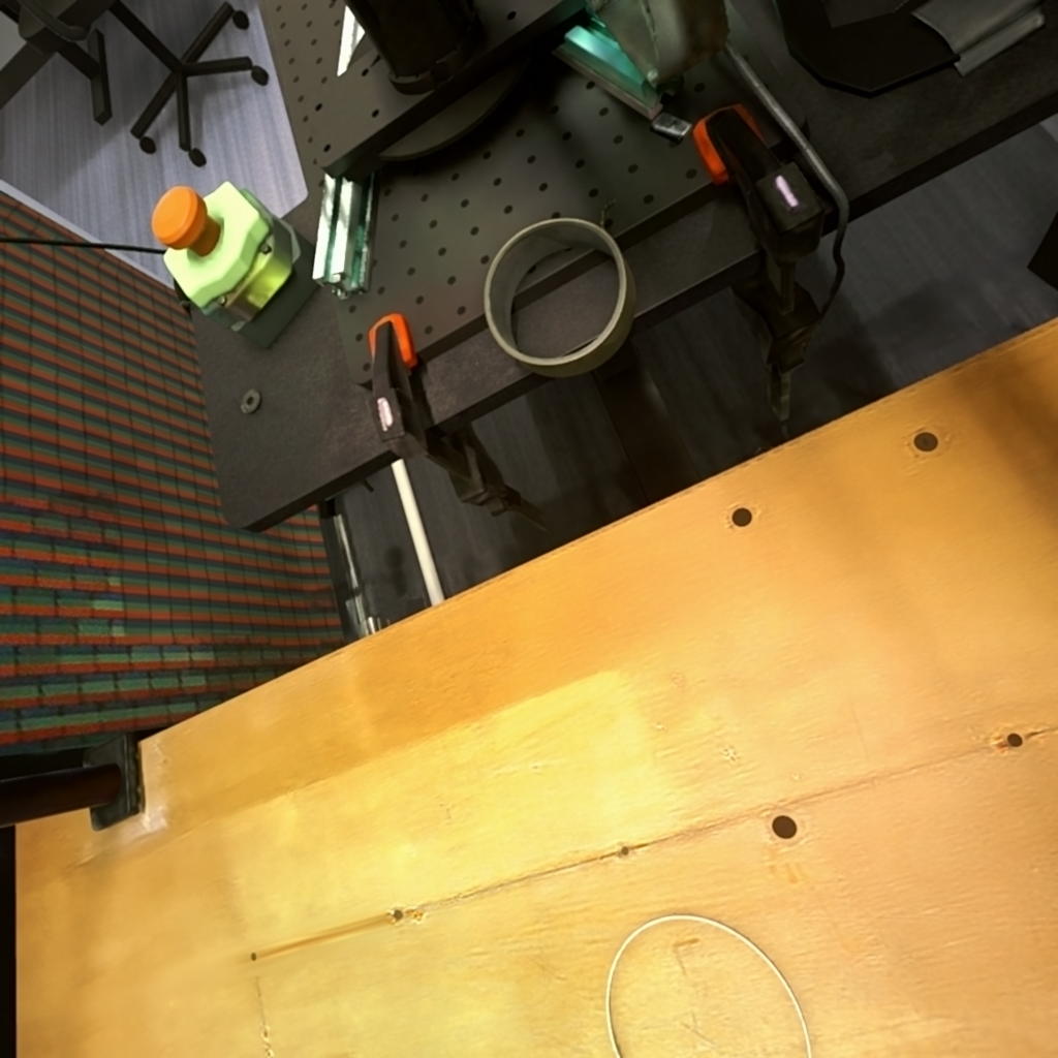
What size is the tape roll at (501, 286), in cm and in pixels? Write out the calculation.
Physical size ≈ 8.4 cm
Edges: (542, 222), (577, 374)
Size in the image = √((577 − 542)² + (374 − 222)²) = 156 px
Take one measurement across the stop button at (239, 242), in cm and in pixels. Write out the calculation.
Physical size ≈ 8.5 cm
Edges: (193, 300), (268, 208)
Size in the image = √((268 − 193)² + (300 − 208)²) = 119 px
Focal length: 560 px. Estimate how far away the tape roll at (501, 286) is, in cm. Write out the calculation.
Depth = focal length × physical size ÷ size in the image = 560 × 8.4 ÷ 156 = 30.2 cm
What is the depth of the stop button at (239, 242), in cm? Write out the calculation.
Depth = focal length × physical size ÷ size in the image = 560 × 8.5 ÷ 119 = 40.0 cm
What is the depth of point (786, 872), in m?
0.229
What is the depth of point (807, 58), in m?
0.310
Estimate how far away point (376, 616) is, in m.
1.374
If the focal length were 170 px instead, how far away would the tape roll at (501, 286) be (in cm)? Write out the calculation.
Depth = focal length × physical size ÷ size in the image = 170 × 8.4 ÷ 156 = 9.2 cm
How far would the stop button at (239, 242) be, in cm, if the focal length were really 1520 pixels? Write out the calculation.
Depth = focal length × physical size ÷ size in the image = 1520 × 8.5 ÷ 119 = 108.6 cm
